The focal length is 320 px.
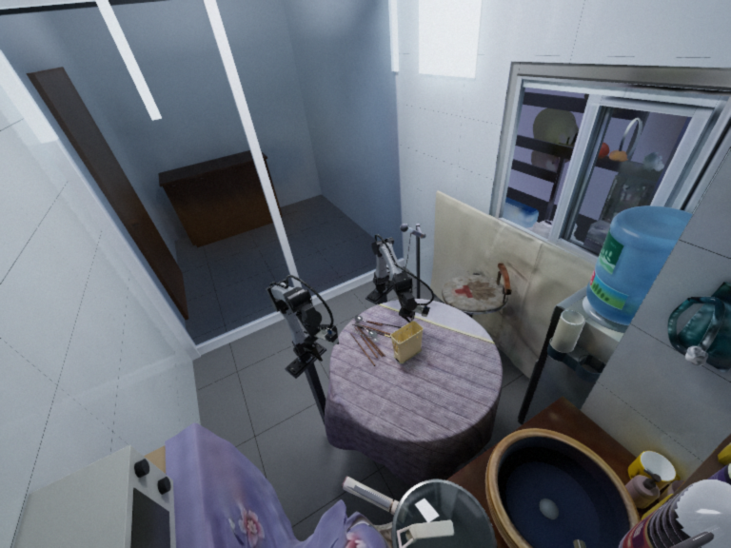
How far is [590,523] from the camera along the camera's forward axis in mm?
985

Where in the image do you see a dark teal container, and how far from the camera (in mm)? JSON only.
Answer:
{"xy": [699, 340], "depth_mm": 825}

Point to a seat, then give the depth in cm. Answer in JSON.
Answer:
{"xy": [467, 300], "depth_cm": 200.0}

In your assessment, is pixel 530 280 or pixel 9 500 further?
pixel 530 280

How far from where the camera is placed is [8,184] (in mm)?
1220

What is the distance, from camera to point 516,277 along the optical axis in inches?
79.92

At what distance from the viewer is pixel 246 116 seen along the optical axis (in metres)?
2.019

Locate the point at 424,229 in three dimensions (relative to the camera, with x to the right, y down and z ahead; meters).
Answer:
(0.516, -0.384, 2.801)

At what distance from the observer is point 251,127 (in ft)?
6.780

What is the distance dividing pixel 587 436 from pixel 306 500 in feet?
4.842

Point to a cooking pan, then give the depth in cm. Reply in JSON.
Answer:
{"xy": [358, 488], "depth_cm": 106.8}

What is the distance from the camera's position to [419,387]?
1.444 metres

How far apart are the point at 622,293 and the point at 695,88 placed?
701mm

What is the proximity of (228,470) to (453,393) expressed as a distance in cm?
94.2

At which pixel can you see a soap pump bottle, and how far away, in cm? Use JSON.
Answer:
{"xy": [639, 486], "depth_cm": 99.9}

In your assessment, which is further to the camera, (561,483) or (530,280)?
(530,280)

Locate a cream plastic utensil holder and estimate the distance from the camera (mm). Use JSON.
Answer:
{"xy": [406, 341], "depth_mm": 1470}

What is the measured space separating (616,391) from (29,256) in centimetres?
215.1

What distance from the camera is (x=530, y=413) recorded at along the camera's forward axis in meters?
1.882

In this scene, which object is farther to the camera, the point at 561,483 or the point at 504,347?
the point at 504,347

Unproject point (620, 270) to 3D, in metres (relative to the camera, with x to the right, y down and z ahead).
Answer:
(0.900, -0.012, 1.140)

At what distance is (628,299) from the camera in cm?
116.3
